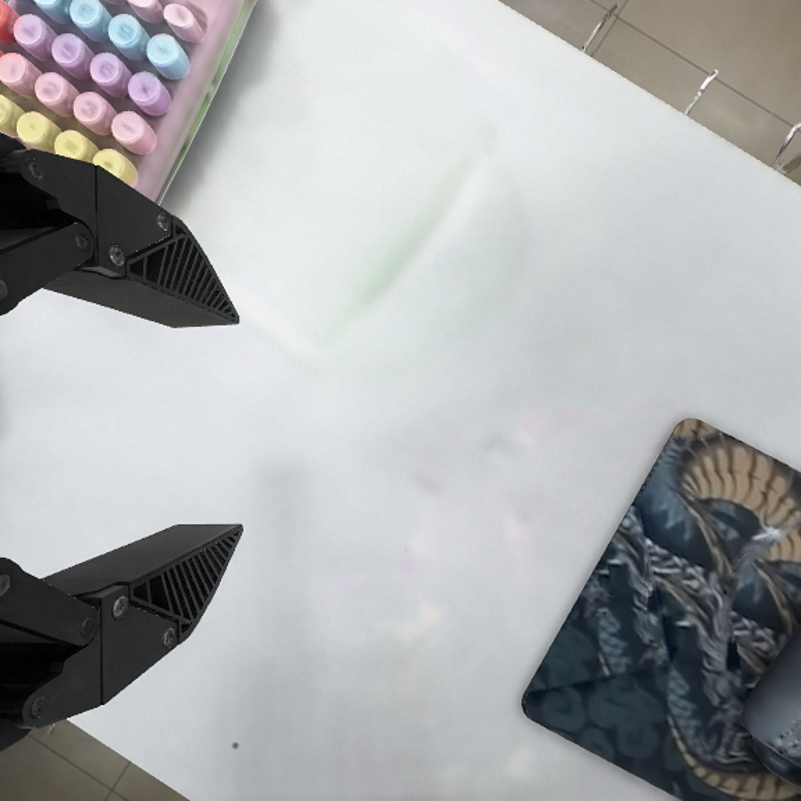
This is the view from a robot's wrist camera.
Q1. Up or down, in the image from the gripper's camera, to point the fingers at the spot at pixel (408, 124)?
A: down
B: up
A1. B

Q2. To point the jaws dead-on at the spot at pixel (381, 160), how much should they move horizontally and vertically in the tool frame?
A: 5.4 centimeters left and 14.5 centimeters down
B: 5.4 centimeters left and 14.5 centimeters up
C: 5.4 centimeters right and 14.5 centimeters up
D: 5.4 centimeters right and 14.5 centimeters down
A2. C

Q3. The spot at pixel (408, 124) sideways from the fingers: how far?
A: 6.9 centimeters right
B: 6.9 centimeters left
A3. A

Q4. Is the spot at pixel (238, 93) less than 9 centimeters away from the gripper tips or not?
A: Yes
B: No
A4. B

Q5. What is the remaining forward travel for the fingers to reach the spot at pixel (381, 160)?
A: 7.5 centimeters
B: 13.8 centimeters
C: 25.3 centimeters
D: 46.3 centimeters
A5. A

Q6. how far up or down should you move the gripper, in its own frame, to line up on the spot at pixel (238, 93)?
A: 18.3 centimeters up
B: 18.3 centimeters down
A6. A

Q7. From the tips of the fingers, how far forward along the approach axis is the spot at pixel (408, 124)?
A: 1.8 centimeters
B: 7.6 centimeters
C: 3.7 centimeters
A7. B

